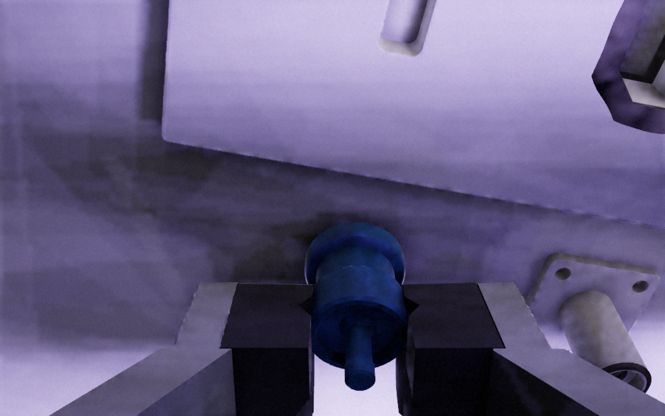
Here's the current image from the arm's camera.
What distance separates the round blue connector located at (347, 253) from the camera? About 0.083 meters.
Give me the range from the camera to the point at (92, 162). About 0.087 meters.
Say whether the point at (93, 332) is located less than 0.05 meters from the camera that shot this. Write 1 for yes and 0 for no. 0
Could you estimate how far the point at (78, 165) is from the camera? About 0.088 meters.
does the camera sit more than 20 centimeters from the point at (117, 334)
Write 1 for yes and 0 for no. 0
